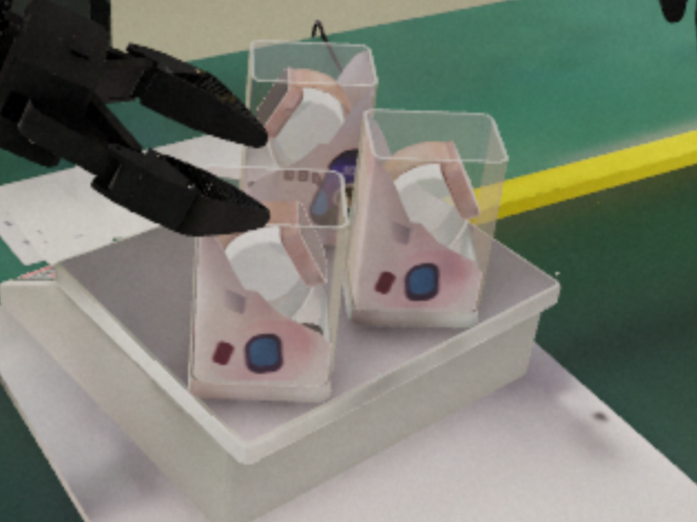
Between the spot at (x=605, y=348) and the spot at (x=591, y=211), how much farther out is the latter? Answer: Around 17.4 cm deeper.
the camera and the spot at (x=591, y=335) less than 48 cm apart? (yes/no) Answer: No.
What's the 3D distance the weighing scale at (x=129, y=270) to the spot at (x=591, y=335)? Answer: About 40.9 cm apart.
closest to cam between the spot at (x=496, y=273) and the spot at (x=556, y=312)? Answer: The spot at (x=496, y=273) is nearer the lens.
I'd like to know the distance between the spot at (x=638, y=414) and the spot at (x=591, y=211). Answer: I get 29.2 cm.
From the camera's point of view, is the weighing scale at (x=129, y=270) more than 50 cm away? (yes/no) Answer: Yes.
